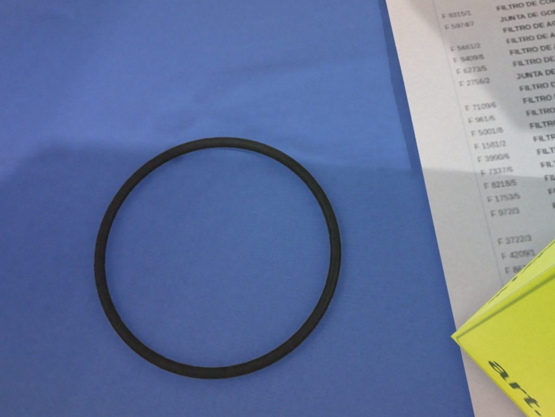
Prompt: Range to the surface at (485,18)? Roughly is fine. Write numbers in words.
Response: Twenty-one centimetres.

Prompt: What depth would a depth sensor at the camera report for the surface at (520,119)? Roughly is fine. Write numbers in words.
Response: Twenty centimetres.

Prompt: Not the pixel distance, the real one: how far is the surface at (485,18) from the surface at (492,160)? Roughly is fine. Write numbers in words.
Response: Five centimetres.

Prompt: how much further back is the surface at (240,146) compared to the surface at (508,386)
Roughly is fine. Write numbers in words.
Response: Four centimetres.

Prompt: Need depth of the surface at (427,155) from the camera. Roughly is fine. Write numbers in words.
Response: Twenty centimetres.

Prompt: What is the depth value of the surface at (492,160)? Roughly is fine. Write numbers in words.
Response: Twenty centimetres.

